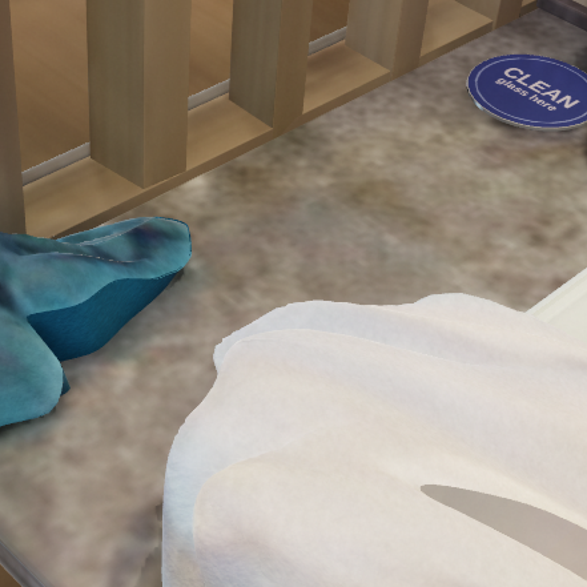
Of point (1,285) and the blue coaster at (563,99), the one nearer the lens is point (1,285).
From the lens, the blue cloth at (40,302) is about 579 millimetres away.
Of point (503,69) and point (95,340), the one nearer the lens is point (95,340).
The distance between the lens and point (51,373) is 576 millimetres.
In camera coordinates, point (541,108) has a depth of 794 millimetres.
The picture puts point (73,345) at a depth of 604 millimetres.
